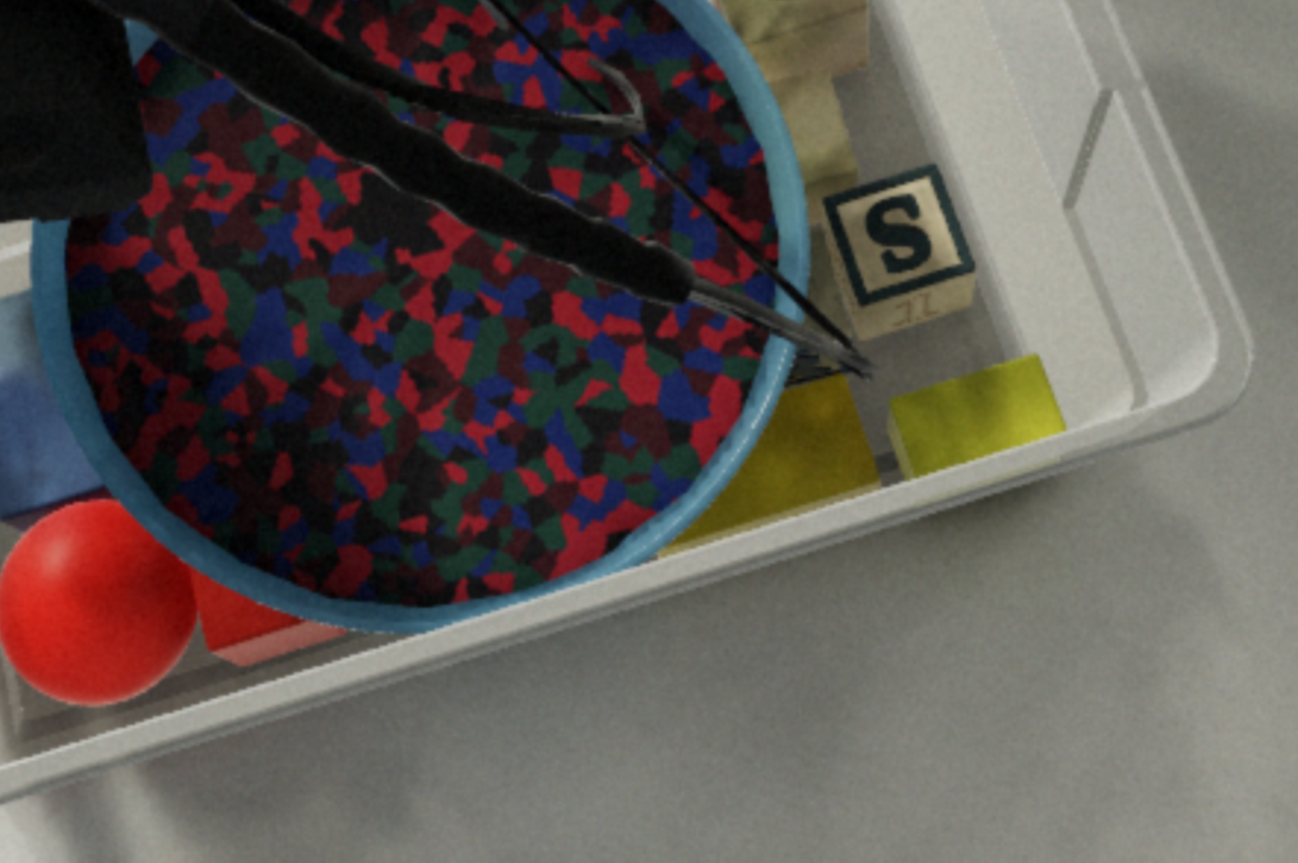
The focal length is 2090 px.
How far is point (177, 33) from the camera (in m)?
0.30
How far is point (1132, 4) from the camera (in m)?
0.56
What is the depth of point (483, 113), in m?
0.34
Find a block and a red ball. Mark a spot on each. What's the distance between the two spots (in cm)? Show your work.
Block: pixel (929, 262), depth ≈ 50.6 cm
Red ball: pixel (66, 591), depth ≈ 49.1 cm
Offset across the image ≈ 21.9 cm
Depth offset = 50.6 − 49.1 = 1.5 cm
Distance = √(offset across the image² + depth offset²) = √(21.9² + 1.5²) = 22.0 cm
